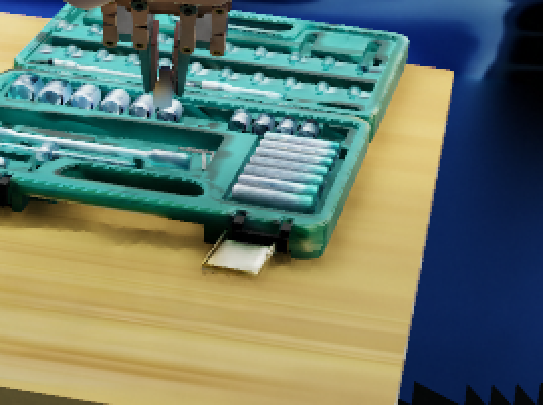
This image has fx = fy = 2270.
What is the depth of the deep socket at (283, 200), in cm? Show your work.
Real span ≈ 4.9 cm
Endpoints: (232, 192), (314, 205)
Span in pixels = √((314 - 232)² + (205 - 192)²) = 83 px
Depth = focal length · real span / span in pixels = 2270 · 4.9 / 83 = 134.0 cm
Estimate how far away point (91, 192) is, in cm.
134.6
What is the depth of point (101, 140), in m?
1.47
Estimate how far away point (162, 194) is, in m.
1.35
